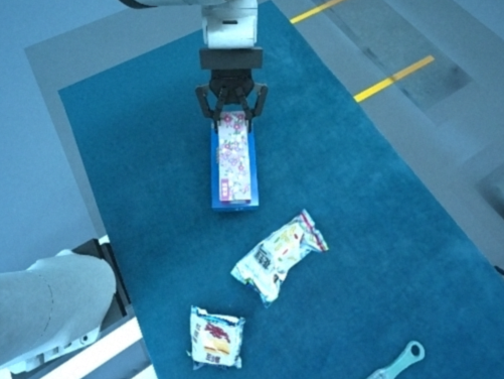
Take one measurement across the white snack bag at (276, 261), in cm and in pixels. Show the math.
Actual size ≈ 17.5 cm
Endpoints: (250, 287), (314, 226)
Apparent size = √((314 − 250)² + (287 − 226)²) = 88 px
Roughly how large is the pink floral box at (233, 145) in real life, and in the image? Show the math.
Actual size ≈ 19.1 cm
Endpoints: (232, 112), (235, 203)
Apparent size = √((235 − 232)² + (203 − 112)²) = 91 px
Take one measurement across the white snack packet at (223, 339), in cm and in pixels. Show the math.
Actual size ≈ 9.2 cm
Endpoints: (191, 337), (241, 341)
Apparent size = √((241 − 191)² + (341 − 337)²) = 50 px
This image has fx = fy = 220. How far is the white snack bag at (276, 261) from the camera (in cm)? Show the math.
Distance = focal length × actual size ÷ apparent size = 220 × 17.5 ÷ 88 = 43.8 cm
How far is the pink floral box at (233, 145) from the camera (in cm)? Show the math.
Distance = focal length × actual size ÷ apparent size = 220 × 19.1 ÷ 91 = 46.2 cm
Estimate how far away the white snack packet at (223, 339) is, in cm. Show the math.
Distance = focal length × actual size ÷ apparent size = 220 × 9.2 ÷ 50 = 40.5 cm
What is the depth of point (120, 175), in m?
0.527
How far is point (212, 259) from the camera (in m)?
0.472
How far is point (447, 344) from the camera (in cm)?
42.9
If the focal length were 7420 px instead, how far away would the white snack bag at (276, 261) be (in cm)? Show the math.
Distance = focal length × actual size ÷ apparent size = 7420 × 17.5 ÷ 88 = 1475.6 cm
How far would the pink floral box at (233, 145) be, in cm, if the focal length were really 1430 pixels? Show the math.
Distance = focal length × actual size ÷ apparent size = 1430 × 19.1 ÷ 91 = 300.1 cm
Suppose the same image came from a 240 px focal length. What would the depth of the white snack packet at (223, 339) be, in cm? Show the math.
Distance = focal length × actual size ÷ apparent size = 240 × 9.2 ÷ 50 = 44.2 cm
